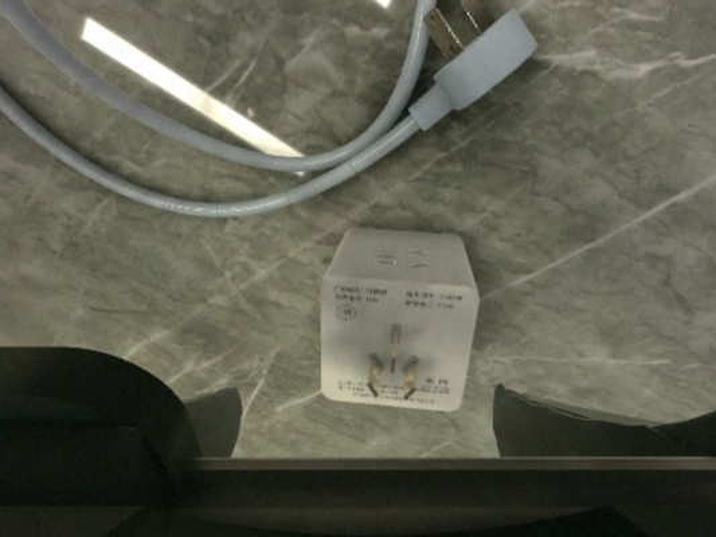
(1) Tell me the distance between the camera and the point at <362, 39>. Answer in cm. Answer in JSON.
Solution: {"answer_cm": 17.5}
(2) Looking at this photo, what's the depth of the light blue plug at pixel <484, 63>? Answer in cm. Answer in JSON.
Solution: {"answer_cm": 14.2}
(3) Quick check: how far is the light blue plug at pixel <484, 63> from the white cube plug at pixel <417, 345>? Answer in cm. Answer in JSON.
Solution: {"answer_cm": 10.5}
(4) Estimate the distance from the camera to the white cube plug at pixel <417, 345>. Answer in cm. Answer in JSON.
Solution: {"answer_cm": 16.5}
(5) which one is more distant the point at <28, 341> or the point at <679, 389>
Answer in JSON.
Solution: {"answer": "point at <28, 341>"}
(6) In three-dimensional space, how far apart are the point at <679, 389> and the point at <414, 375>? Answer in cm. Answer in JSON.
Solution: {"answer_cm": 17.1}
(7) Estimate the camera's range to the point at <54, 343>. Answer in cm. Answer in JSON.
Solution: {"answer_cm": 26.6}
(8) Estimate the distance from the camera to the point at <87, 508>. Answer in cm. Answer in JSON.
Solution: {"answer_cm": 1.4}
